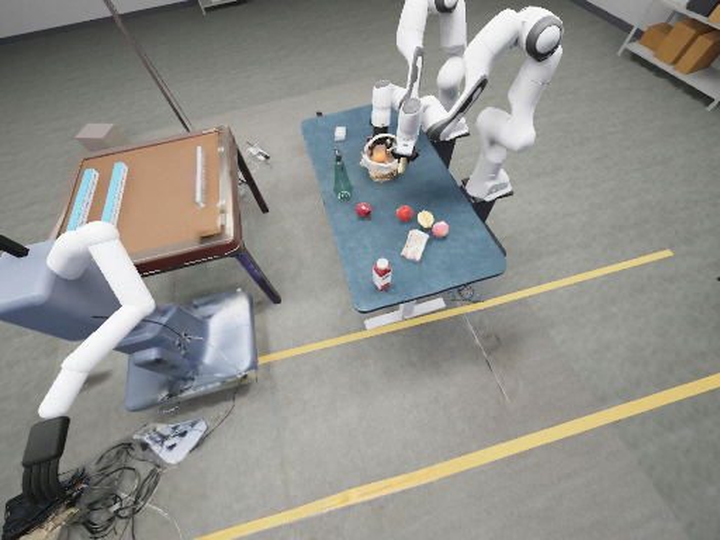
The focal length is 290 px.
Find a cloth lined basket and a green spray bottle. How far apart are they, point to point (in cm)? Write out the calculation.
Cloth lined basket: at (388, 169), depth ~ 146.9 cm
Green spray bottle: at (343, 193), depth ~ 145.8 cm
Difference across the image ~ 26.0 cm
Depth difference = 146.9 - 145.8 = 1.1 cm
Total distance = sqrt(difference across the image**2 + depth difference**2) = sqrt(26.0**2 + 1.1**2) = 26.0 cm
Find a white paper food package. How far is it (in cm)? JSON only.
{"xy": [421, 238], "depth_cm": 133.8}
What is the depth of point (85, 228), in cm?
86.0
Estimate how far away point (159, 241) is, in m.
1.46
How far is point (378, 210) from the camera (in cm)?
148.1
